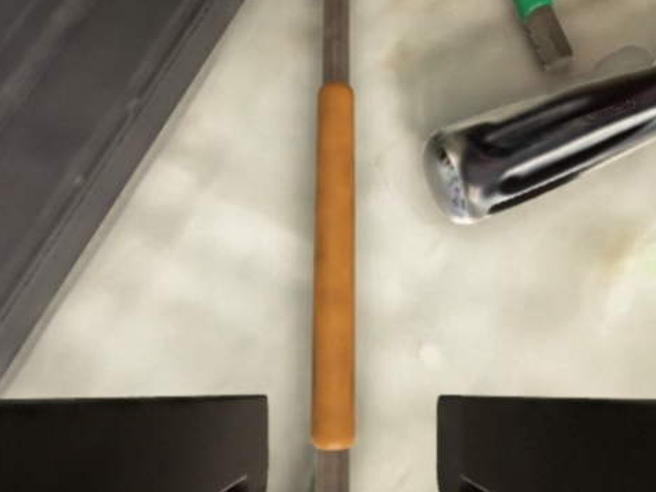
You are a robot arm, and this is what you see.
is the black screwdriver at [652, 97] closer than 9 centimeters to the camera no
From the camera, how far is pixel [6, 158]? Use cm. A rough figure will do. 9 centimeters
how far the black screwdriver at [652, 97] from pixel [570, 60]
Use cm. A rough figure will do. 3 centimeters
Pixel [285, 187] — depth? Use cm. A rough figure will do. 14 centimeters
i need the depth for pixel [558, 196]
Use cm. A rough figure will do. 13 centimeters
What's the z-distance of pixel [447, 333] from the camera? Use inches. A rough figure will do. 5 inches
